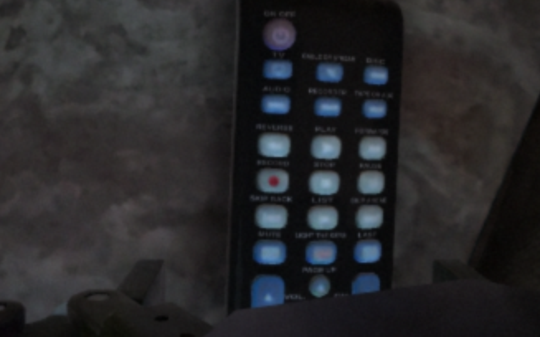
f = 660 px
Input: How far is the black remote at column 301, row 65 from where the picture was taken? Tell me briefly.
Output: 17.8 centimeters from the camera.
Input: Identify the one closer to the camera: the point at column 42, row 76 or the point at column 418, row 42. Tell me briefly.
Output: the point at column 42, row 76
Input: Where along the depth axis is the point at column 367, row 86, counting from the camera? Tell me briefly.
Output: 18.4 centimeters, roughly.
Input: Can you tell how far the point at column 78, row 190 is from the camera? Tell me briefly.
Output: Depth: 18.9 centimeters.
Input: What's the z-distance of the point at column 4, row 128 from the camera? Answer in a sentence.
Output: Its depth is about 18.2 centimeters.
Input: The point at column 270, row 293 or the point at column 402, row 142: which one is nearer the camera? Answer in a sentence.
Output: The point at column 270, row 293 is nearer.
